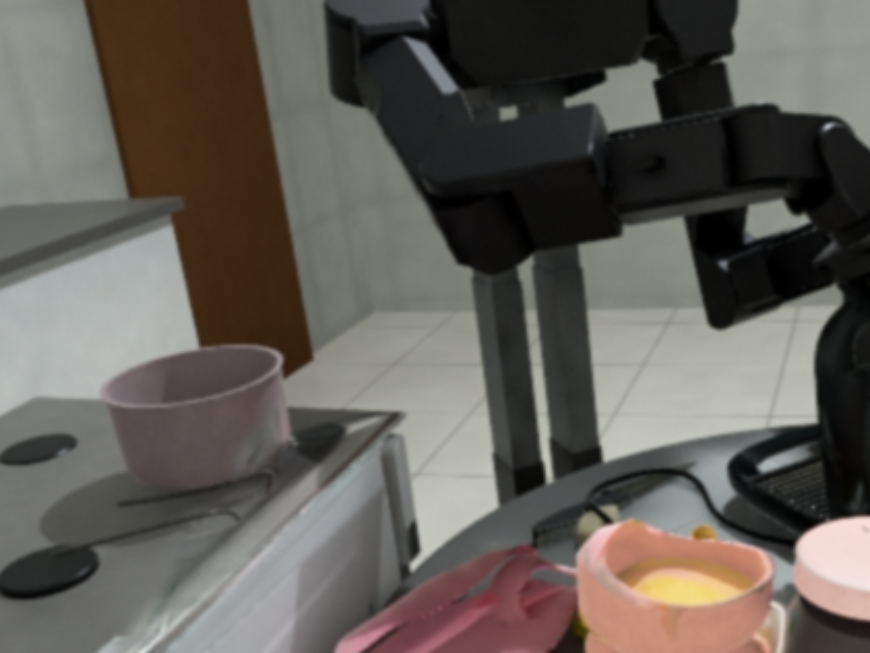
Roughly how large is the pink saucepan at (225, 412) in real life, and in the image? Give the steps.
Real size: about 14.6 cm
Opposite edges: (115, 434), (286, 400)
Apparent size = sqrt((286 - 115)^2 + (434 - 400)^2) = 174 px
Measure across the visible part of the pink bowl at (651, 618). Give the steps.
Real size: about 11.9 cm
Opposite edges: (578, 609), (766, 618)
Apparent size = sqrt((766 - 578)^2 + (618 - 609)^2) = 188 px
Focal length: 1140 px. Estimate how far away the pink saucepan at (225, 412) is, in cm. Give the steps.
Depth = focal length * real size / apparent size = 1140 * 14.6 / 174 = 95.7 cm
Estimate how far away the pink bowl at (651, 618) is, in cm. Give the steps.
Depth = focal length * real size / apparent size = 1140 * 11.9 / 188 = 72.2 cm
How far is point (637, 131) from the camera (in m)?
1.010
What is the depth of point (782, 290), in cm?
140.9
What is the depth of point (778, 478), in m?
1.163
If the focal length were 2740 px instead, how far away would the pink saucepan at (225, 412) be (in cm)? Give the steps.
Depth = focal length * real size / apparent size = 2740 * 14.6 / 174 = 229.9 cm
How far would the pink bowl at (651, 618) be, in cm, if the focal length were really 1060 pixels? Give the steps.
Depth = focal length * real size / apparent size = 1060 * 11.9 / 188 = 67.1 cm
